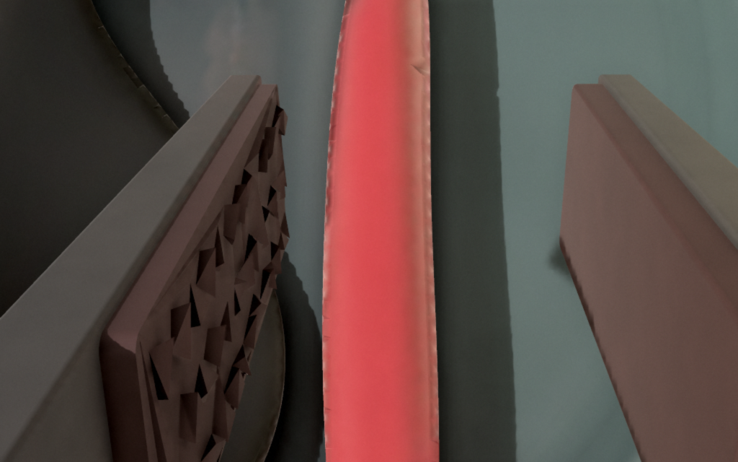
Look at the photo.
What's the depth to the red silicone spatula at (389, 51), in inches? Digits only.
5.7
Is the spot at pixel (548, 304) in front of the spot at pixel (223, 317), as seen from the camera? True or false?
false
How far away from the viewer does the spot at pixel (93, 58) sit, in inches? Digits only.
6.2
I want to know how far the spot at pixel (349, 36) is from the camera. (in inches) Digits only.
5.8
